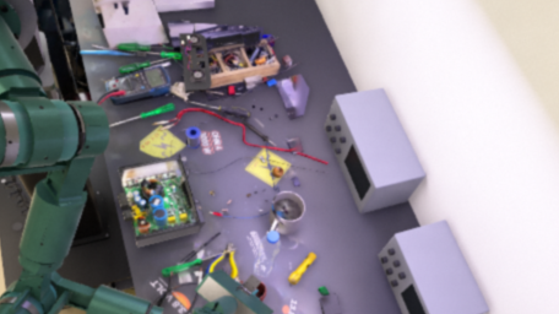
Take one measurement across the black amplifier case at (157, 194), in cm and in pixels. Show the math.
Actual span ~ 21.4 cm
Edge pixels: (149, 160), (169, 239)
Span in pixels = sqrt((169 - 149)**2 + (239 - 160)**2) = 81 px
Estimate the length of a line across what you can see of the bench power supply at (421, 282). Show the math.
Actual span ~ 21.3 cm
Edge pixels: (394, 294), (468, 263)
Span in pixels = sqrt((468 - 394)**2 + (294 - 263)**2) = 80 px
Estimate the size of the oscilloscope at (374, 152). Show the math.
Actual span ~ 34.4 cm
Edge pixels: (350, 93), (396, 203)
Span in pixels = sqrt((396 - 350)**2 + (203 - 93)**2) = 119 px
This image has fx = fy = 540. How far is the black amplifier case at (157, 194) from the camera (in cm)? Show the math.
Distance from the camera = focal length * actual span / span in pixels = 540 * 21.4 / 81 = 142.7 cm
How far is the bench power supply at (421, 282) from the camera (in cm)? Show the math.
Distance from the camera = focal length * actual span / span in pixels = 540 * 21.3 / 80 = 143.8 cm
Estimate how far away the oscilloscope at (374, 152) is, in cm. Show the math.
Distance from the camera = focal length * actual span / span in pixels = 540 * 34.4 / 119 = 156.1 cm
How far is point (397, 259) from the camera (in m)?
1.381
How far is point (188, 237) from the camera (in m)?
1.380
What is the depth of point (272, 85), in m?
1.680
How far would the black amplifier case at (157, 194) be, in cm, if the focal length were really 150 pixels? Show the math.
Distance from the camera = focal length * actual span / span in pixels = 150 * 21.4 / 81 = 39.6 cm
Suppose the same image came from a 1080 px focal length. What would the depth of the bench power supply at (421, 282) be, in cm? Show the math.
Distance from the camera = focal length * actual span / span in pixels = 1080 * 21.3 / 80 = 287.6 cm
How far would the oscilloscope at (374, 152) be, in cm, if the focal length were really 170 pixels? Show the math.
Distance from the camera = focal length * actual span / span in pixels = 170 * 34.4 / 119 = 49.1 cm
